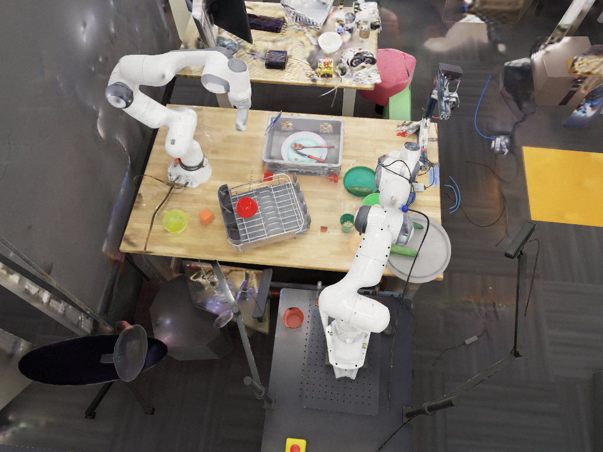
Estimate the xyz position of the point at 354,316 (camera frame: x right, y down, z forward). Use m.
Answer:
(0.182, 0.308, 1.517)

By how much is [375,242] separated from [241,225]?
83.7 cm

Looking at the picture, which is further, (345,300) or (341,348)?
(341,348)

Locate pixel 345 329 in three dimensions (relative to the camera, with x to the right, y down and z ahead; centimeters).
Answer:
(16.4, 38.1, 164.3)

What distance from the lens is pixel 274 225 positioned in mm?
2149

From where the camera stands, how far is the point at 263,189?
2.235 m

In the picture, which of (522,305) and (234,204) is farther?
(234,204)

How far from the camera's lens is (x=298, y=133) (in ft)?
7.856

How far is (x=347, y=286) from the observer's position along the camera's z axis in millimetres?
1527

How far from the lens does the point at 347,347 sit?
5.738ft

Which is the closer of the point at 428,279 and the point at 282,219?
the point at 428,279

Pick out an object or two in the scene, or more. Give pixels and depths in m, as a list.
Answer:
- red bowl (247, 204): 2.116 m
- yellow green bowl (173, 225): 2.192 m
- gray utensil holder (227, 209): 2.097 m

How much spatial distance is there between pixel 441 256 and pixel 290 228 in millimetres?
719

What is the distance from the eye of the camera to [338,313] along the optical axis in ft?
5.024

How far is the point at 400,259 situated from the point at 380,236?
0.612 metres

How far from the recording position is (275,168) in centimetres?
226.1

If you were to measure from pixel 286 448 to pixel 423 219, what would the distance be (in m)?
1.190

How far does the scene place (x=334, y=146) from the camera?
2328 mm
